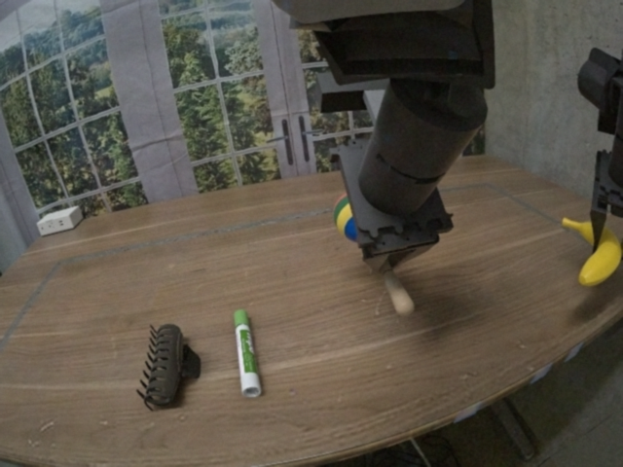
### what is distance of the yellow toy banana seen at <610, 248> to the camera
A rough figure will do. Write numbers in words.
twenty-five centimetres

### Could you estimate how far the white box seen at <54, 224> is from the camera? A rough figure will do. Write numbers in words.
sixty-nine centimetres

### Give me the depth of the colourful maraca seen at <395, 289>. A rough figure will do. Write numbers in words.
twenty-seven centimetres

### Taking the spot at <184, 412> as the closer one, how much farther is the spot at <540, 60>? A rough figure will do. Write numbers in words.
thirty-six centimetres

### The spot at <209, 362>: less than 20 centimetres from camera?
nope

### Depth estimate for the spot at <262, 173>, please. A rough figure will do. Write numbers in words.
eighty-four centimetres

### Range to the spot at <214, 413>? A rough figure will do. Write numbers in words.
twenty-six centimetres

